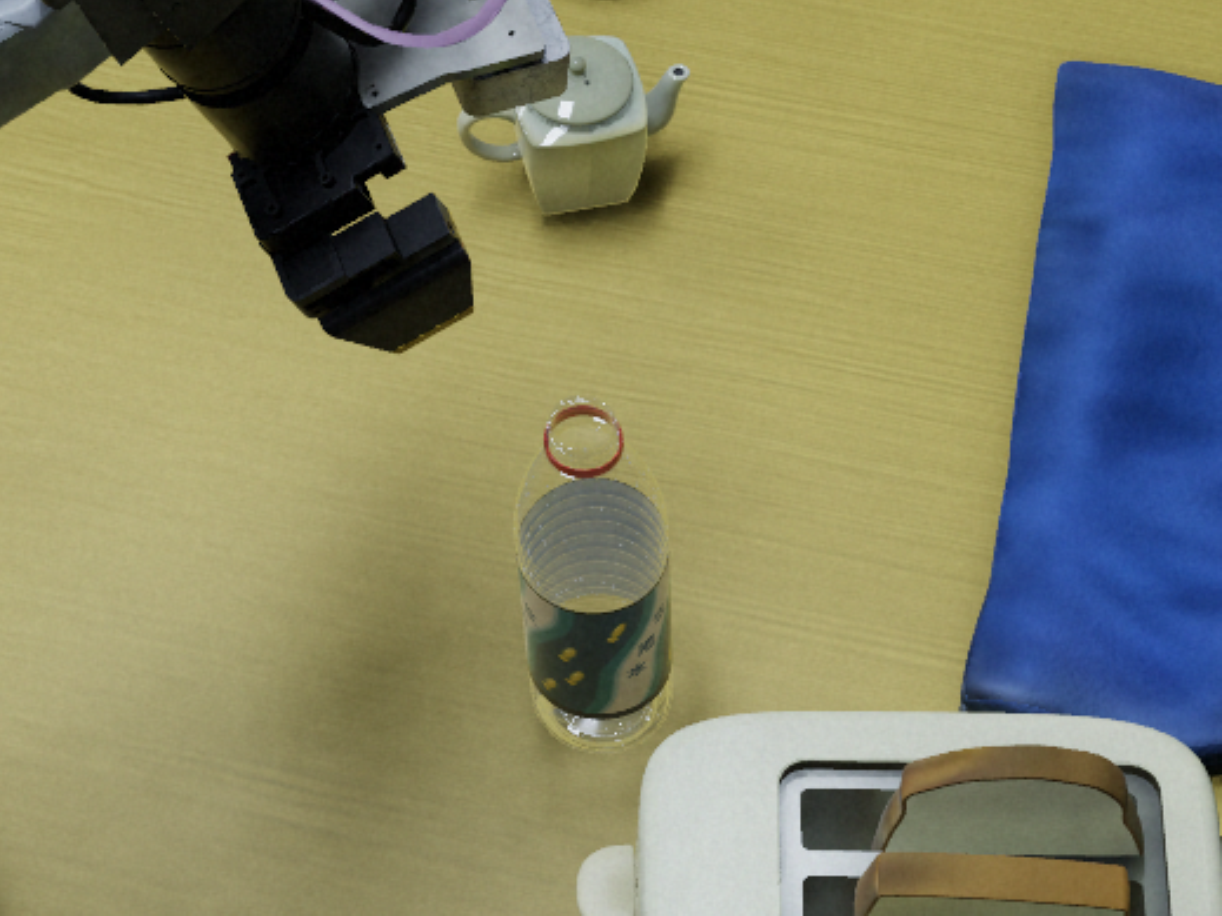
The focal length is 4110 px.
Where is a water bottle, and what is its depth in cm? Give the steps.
Location: (620, 679)
Edge pixels: (518, 577), (668, 571)
Apparent size = √((668 - 518)² + (577 - 571)²) = 150 px
Real size ≈ 6.1 cm
Distance from the camera = focal length × real size / apparent size = 4110 × 6.1 / 150 = 167.1 cm
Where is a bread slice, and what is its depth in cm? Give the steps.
Location: (1093, 820)
Edge pixels: (890, 799), (1131, 799)
Apparent size = 1131 - 890 = 241 px
Real size ≈ 9.0 cm
Distance from the camera = focal length × real size / apparent size = 4110 × 9.0 / 241 = 153.5 cm
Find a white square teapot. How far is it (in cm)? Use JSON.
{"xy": [547, 156], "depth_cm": 188.1}
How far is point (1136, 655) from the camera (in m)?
1.764
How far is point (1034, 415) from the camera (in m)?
1.833
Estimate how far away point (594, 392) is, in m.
1.876
